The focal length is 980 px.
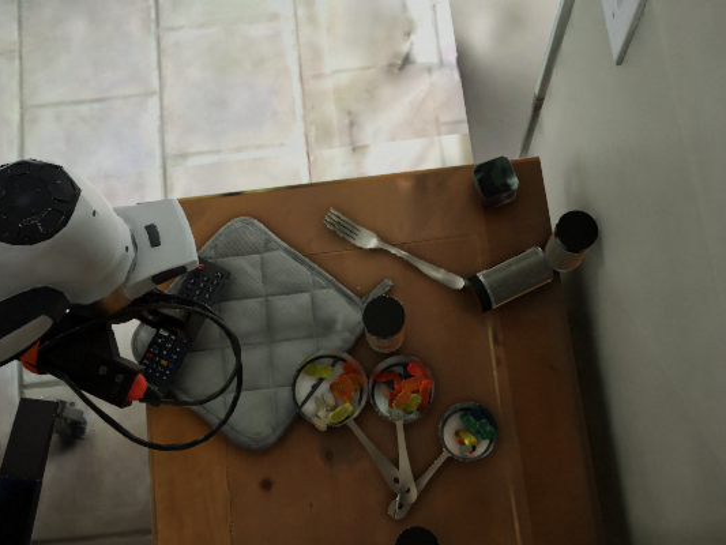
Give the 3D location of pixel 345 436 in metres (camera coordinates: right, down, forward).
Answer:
(-0.019, 0.181, 1.085)

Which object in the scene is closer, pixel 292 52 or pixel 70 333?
pixel 70 333

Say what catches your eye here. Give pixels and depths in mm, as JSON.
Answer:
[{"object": "metal fork", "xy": [448, 278], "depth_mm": 1127}, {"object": "large steel measuring cup", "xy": [300, 383], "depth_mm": 1092}, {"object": "small steel measuring cup", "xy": [448, 420], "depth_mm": 1084}, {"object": "spice jar", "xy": [510, 284], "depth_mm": 1082}]

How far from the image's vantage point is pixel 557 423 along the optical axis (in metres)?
1.08

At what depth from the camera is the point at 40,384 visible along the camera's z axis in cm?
200.4

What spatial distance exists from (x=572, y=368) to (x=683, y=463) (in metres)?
0.26

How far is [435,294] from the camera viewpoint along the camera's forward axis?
3.691 ft

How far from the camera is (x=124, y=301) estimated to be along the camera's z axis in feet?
2.77

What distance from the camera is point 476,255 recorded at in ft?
3.73

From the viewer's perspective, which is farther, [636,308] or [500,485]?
[500,485]

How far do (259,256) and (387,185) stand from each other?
17.3 centimetres

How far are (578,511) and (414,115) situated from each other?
1.24 meters

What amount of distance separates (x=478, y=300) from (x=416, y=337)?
0.09m

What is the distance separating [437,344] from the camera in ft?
3.64

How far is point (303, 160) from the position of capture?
6.947 ft

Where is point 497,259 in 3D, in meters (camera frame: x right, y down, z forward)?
(0.155, -0.015, 1.134)

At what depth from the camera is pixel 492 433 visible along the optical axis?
106.3 centimetres

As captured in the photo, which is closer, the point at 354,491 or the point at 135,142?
the point at 354,491
